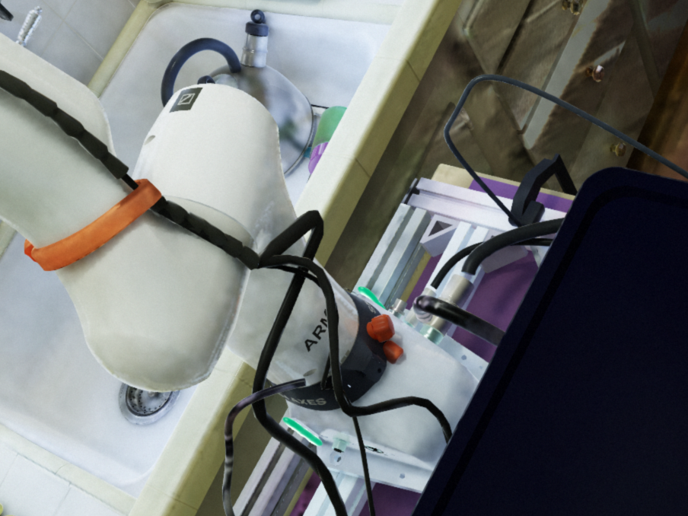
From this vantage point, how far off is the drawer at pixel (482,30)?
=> Roughly 4.7 feet from the viewpoint.
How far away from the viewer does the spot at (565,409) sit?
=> Depth: 2.5 feet.
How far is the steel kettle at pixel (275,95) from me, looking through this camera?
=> Depth: 4.9 feet.
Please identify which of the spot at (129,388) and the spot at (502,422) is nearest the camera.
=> the spot at (502,422)
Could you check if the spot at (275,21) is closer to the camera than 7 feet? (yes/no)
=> Yes.
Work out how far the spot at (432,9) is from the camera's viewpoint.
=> Depth: 4.3 feet.
